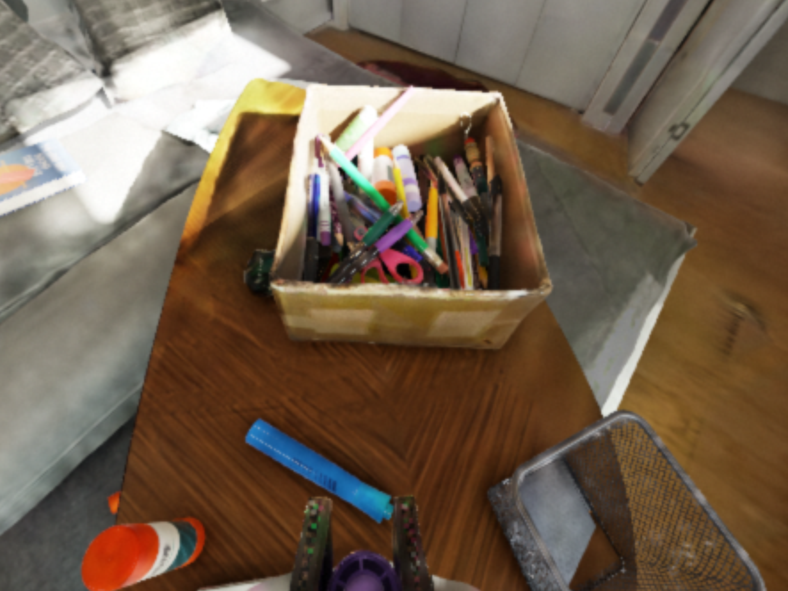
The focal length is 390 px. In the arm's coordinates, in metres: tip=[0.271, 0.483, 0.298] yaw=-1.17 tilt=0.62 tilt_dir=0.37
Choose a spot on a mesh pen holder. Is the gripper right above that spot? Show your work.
Mesh pen holder: at (538, 490)
Where the gripper would land: (356, 516)
Offset right in the image ≈ 0.138 m
Offset up in the image ≈ 0.015 m
Image right, in the arm's axes = (cos(yaw), sin(yaw)) = (cos(-1.17), sin(-1.17)) = (0.390, -0.921)
Image up, in the arm's axes = (-sin(yaw), cos(yaw)) = (0.921, 0.390)
Move = offset right × image right + offset up × image up = 0.138 × (0.390, -0.921) + 0.015 × (0.921, 0.390) = (0.068, -0.121) m
New position = tip + move = (0.271, 0.483) + (0.068, -0.121) = (0.339, 0.362) m
Length of the move = √(0.068² + (-0.121)²) = 0.139 m
Lined up (within 0.02 m)? 0.139 ≥ 0.02, so no
